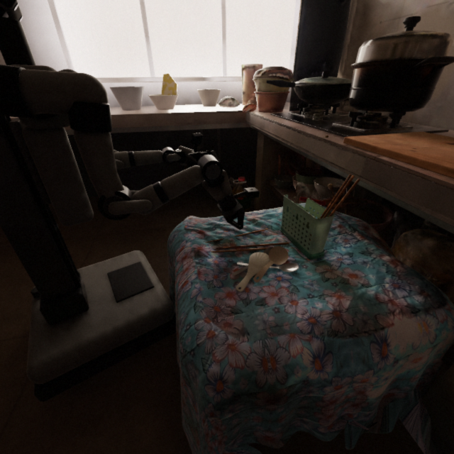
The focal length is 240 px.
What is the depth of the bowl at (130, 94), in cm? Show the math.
Actual size: about 16.0 cm
Opposite edges: (126, 86), (126, 110)
Size in the image = 110 - 86 = 24 px
Distance = focal length * actual size / size in the image = 240 * 16.0 / 24 = 160.0 cm
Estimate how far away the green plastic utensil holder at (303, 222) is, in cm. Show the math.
Actual size: about 15.0 cm
Opposite edges: (297, 243), (311, 199)
Size in the image = sqrt((311 - 297)^2 + (243 - 199)^2) = 46 px
Distance = focal length * actual size / size in the image = 240 * 15.0 / 46 = 78.3 cm
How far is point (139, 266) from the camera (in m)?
1.085
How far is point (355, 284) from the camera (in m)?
0.637
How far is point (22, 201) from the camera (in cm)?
65.8
